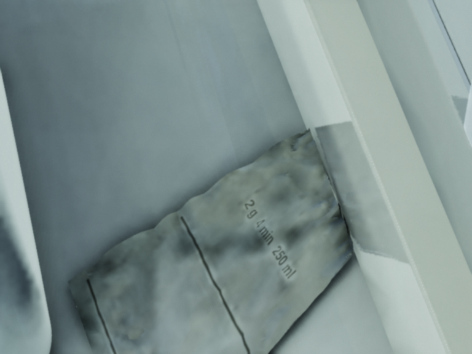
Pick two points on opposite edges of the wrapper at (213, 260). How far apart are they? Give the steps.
True size ≈ 7.9 cm
Endpoints: (180, 209), (270, 350)
Size in pixels = √((270 − 180)² + (350 − 209)²) = 167 px
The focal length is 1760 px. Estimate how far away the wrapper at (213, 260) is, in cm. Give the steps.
Depth = focal length × true size / size in pixels = 1760 × 7.9 / 167 = 83.3 cm
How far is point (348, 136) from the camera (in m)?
0.73
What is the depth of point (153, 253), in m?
0.80
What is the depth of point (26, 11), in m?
0.87
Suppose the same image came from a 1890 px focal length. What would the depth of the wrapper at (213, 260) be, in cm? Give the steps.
Depth = focal length × true size / size in pixels = 1890 × 7.9 / 167 = 89.4 cm
